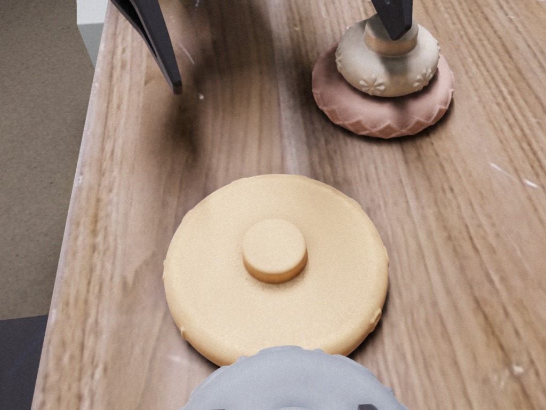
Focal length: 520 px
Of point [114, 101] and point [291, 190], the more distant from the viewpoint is point [114, 101].
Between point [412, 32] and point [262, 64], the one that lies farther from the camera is point [262, 64].
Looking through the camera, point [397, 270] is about 22.6 cm away.
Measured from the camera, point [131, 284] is 22.7 cm away.
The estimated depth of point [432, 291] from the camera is 22.0 cm.
